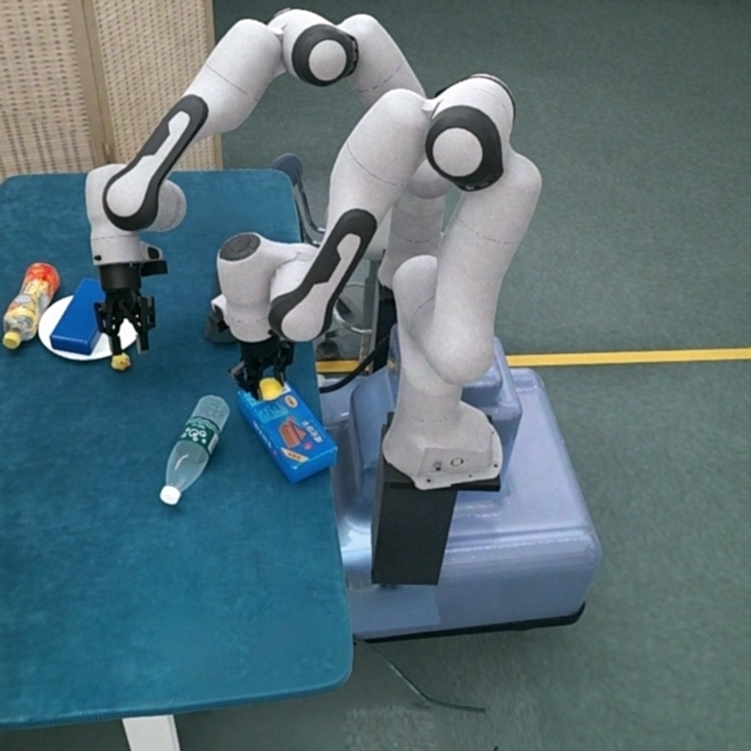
How far from the camera would you say the blue cookie box at column 294, row 455 is?
about 1.70 meters

How far from the camera would you say the orange drink bottle at column 37, row 290 is?
about 1.94 meters

How far from the camera would you say the clear water bottle at column 211, row 419 is?
about 1.73 meters

